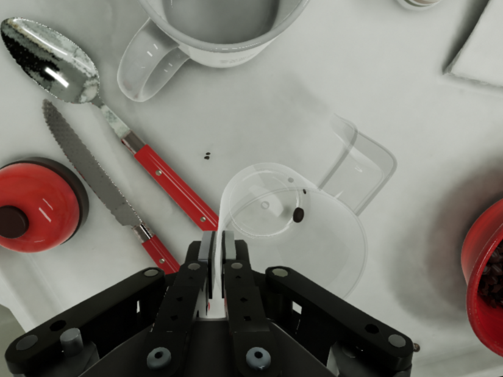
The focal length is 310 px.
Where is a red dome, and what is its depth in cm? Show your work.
Pixel: (15, 209)
Edges: (13, 161), (51, 248)
Apparent size = sqrt((51 - 13)^2 + (248 - 161)^2) = 95 px
True size: about 6.7 cm
Distance = focal length * true size / apparent size = 310 * 6.7 / 95 = 21.9 cm
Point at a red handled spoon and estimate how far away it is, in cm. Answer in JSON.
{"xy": [73, 71], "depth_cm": 21.4}
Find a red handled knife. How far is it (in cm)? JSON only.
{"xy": [91, 169], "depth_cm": 23.6}
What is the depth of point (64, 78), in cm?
21.6
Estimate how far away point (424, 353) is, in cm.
31.1
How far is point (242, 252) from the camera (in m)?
0.161
